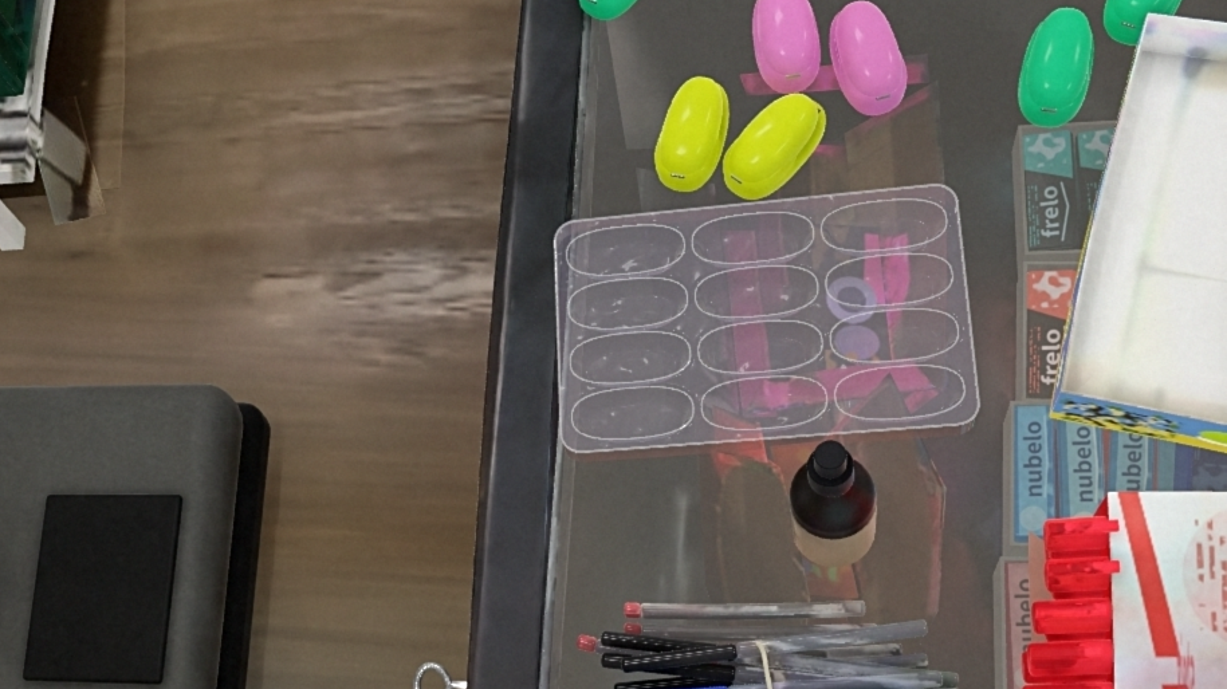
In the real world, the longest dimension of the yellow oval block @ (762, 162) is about 5.7 centimeters.
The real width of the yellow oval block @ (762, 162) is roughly 3.3 centimeters.
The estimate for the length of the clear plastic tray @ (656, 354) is 19.1 centimeters.
